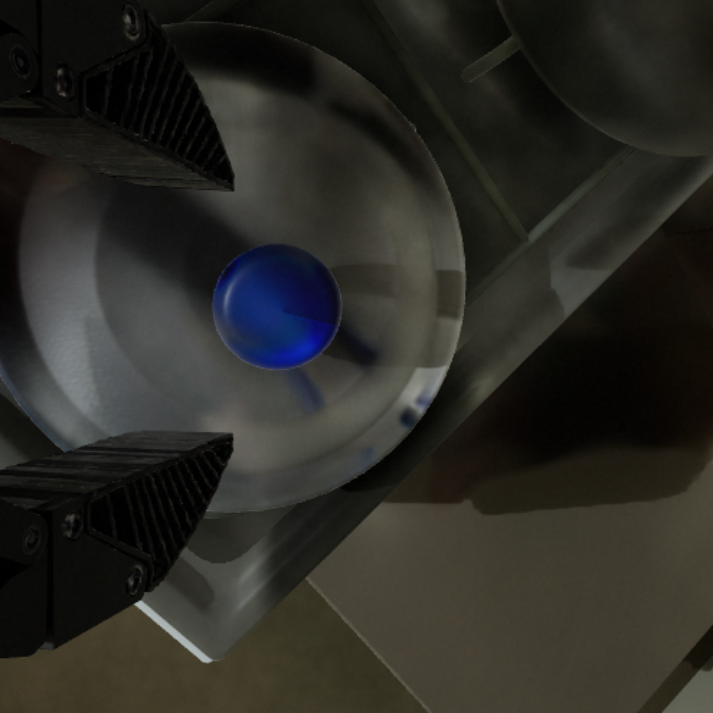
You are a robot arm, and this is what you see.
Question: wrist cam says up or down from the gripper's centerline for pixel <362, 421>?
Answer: down

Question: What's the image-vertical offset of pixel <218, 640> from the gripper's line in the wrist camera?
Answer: down: 0.137 metres

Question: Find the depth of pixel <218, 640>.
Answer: 0.315 metres

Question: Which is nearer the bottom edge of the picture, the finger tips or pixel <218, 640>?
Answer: pixel <218, 640>

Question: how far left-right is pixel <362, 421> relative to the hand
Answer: right: 0.017 metres

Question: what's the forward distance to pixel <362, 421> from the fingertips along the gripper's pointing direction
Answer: 0.106 metres

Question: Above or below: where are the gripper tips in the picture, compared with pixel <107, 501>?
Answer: above

